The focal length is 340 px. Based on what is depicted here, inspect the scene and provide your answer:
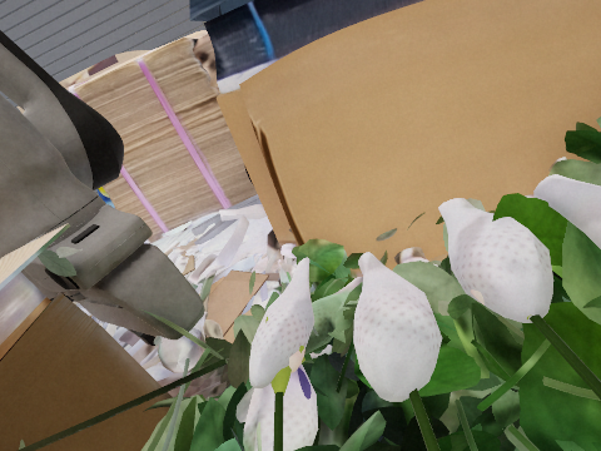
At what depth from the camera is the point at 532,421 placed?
0.454 ft

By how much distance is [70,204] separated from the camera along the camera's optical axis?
270mm

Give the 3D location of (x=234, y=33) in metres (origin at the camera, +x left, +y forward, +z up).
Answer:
(0.074, 0.382, 0.218)

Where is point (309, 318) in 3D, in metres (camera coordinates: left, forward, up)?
(-0.005, 0.161, -0.045)

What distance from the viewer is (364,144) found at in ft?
1.05

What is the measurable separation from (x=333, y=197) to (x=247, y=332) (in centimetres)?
15.4

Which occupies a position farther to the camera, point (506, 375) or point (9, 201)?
point (9, 201)

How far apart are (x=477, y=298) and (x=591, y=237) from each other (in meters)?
0.06

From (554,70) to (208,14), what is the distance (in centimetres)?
40.4

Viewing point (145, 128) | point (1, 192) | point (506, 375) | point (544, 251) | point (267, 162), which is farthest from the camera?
point (145, 128)

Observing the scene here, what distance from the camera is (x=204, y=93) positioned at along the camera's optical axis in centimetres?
54.4

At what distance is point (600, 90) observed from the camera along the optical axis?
29.7 centimetres

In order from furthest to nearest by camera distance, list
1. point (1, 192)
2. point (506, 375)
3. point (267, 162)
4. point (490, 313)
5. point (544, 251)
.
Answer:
point (267, 162) → point (1, 192) → point (490, 313) → point (506, 375) → point (544, 251)

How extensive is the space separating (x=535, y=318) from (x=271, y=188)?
33.7cm

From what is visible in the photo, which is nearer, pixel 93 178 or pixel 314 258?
pixel 314 258

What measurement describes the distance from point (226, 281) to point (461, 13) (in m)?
0.39

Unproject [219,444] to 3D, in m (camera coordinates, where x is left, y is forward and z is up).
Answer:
(0.043, 0.179, -0.116)

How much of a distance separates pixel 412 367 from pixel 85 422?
0.16 m

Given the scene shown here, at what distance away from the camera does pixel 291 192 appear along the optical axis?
351 mm

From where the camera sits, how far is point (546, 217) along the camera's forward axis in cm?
16.2

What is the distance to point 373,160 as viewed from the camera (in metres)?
0.32

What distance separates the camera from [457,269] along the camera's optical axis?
14.9cm
